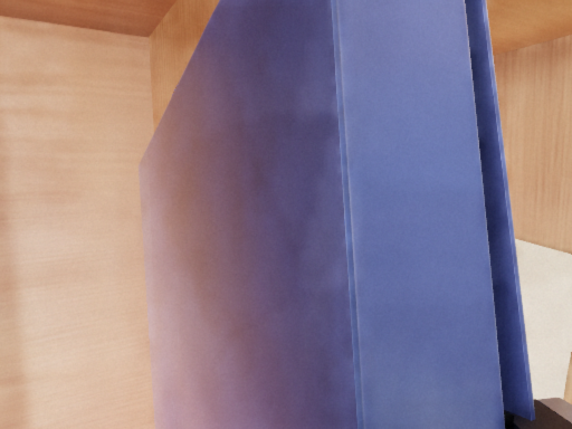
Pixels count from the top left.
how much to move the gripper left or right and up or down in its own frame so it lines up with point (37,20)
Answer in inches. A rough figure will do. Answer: 9 inches to the left, then 9 inches up
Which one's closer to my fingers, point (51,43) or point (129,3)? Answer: Point (129,3)
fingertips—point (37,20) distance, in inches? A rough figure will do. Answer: ~17 inches
